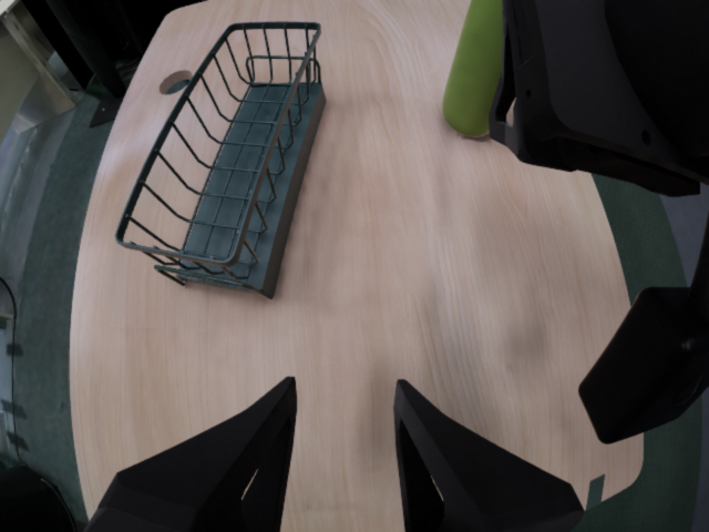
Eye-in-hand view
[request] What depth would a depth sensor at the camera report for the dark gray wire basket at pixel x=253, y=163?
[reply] 287 millimetres
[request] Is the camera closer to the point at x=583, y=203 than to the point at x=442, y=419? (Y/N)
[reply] N
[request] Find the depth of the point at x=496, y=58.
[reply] 213 millimetres
